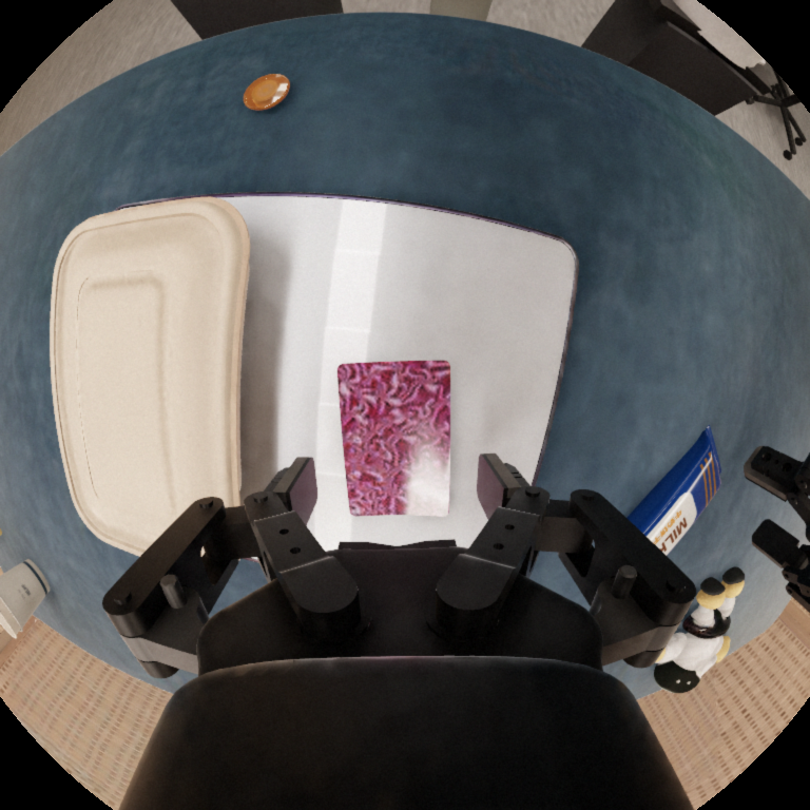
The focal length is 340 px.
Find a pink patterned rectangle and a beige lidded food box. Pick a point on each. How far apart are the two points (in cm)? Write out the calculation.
Pink patterned rectangle: at (413, 417), depth: about 17.8 cm
Beige lidded food box: at (245, 233), depth: about 11.7 cm
Difference in the image plane: about 10.3 cm
Depth difference = 17.8 - 11.7 = 6.1 cm
Straight-line distance = sqrt(difference in the image plane^2 + depth difference^2) = sqrt(10.3^2 + 6.1^2) = 12.0 cm
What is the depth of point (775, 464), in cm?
10.4
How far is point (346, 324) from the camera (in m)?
0.17
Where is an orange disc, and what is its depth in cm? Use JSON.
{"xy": [273, 85], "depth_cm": 12.7}
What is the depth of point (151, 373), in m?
0.13
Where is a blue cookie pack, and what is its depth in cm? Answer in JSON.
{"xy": [697, 485], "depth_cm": 17.7}
